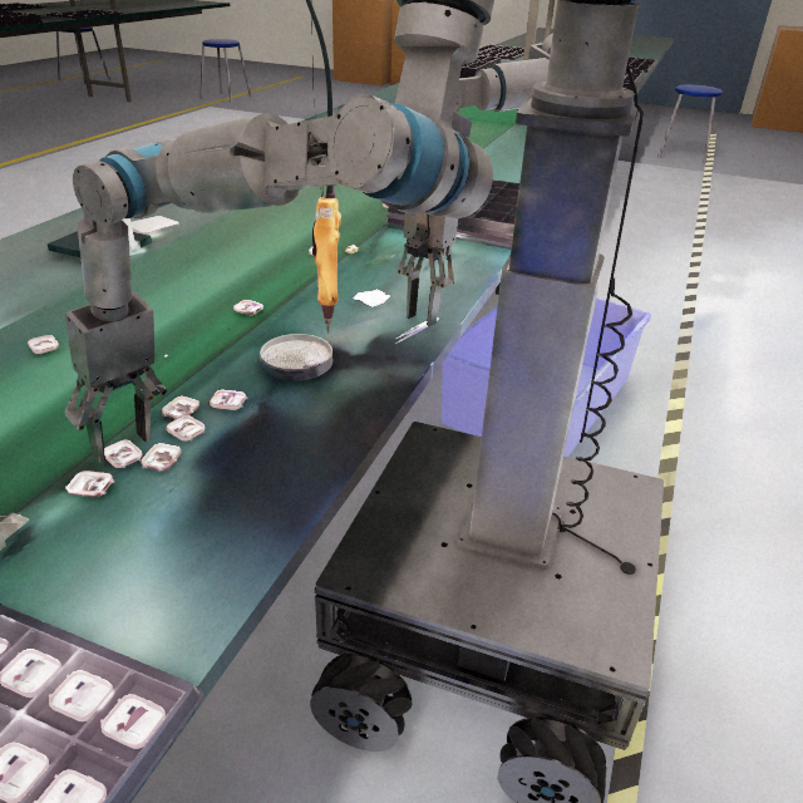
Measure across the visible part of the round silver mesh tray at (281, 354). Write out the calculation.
Actual span ~ 12.1 cm
Edge pixels: (260, 356), (332, 356)
Apparent span = 332 - 260 = 72 px
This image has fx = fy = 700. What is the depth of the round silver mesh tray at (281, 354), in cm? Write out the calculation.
Distance from the camera = focal length * actual span / apparent span = 700 * 12.1 / 72 = 117.6 cm
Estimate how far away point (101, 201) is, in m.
0.66
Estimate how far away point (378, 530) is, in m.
1.38
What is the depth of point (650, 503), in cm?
147.1
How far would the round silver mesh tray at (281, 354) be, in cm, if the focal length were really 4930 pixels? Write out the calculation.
Distance from the camera = focal length * actual span / apparent span = 4930 * 12.1 / 72 = 828.5 cm
